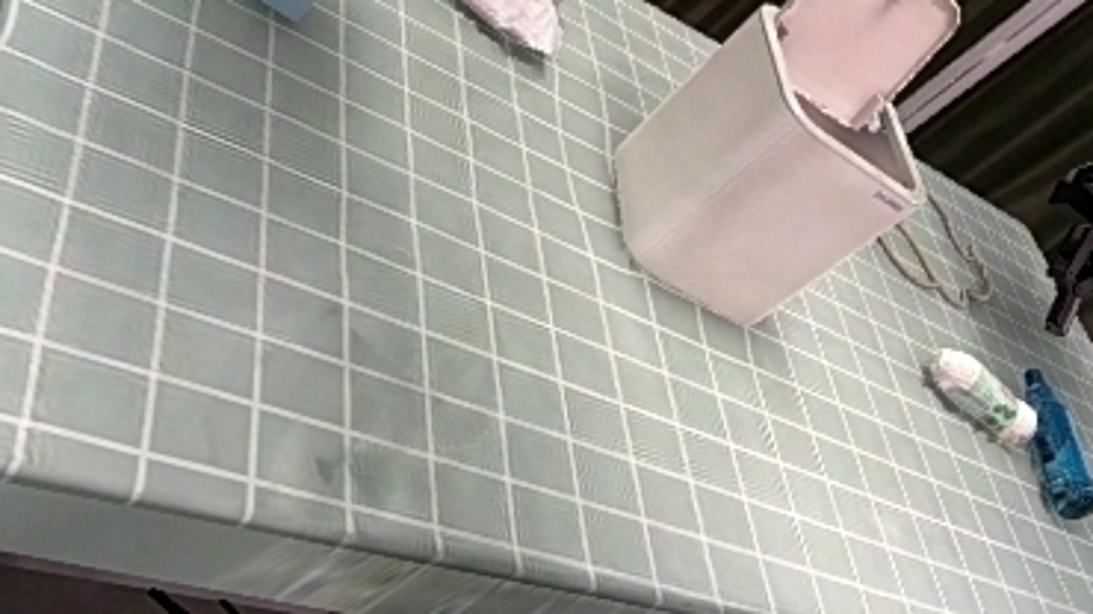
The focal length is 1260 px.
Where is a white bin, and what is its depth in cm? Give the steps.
Location: (810, 157)
Edges: (715, 51), (890, 227)
Size in pixels = sqrt((890 - 715)**2 + (227 - 51)**2) = 248 px
Actual size ~ 17.2 cm
Distance from the camera = focal length * actual size / size in pixels = 1260 * 17.2 / 248 = 87.4 cm
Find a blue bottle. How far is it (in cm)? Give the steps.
Location: (1053, 420)
Edges: (1034, 386), (1081, 519)
Size in pixels = sqrt((1081 - 1034)**2 + (519 - 386)**2) = 141 px
Actual size ~ 13.3 cm
Distance from the camera = focal length * actual size / size in pixels = 1260 * 13.3 / 141 = 118.9 cm
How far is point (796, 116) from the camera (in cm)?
79.8
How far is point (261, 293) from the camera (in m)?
0.62
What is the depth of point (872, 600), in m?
0.82
